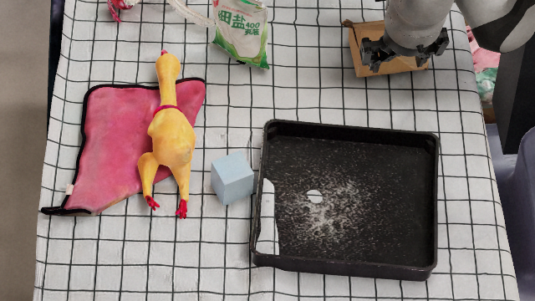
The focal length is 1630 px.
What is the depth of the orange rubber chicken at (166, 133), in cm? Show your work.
Actual size ≈ 7.7 cm
Edges: (148, 131), (196, 137)
Apparent size = √((196 - 148)² + (137 - 131)²) = 48 px
Distance from the camera = focal length × actual size / apparent size = 1630 × 7.7 / 48 = 261.5 cm
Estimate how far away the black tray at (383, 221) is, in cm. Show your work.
Actual size ≈ 28.0 cm
Edges: (256, 192), (437, 208)
Apparent size = √((437 - 256)² + (208 - 192)²) = 182 px
Distance from the camera = focal length × actual size / apparent size = 1630 × 28.0 / 182 = 250.8 cm
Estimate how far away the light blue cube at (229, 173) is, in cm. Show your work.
Actual size ≈ 7.1 cm
Edges: (223, 157), (240, 198)
Apparent size = √((240 - 223)² + (198 - 157)²) = 44 px
Distance from the camera = focal length × actual size / apparent size = 1630 × 7.1 / 44 = 263.0 cm
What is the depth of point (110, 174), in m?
2.544
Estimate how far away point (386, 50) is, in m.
2.546
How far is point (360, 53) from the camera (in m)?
2.587
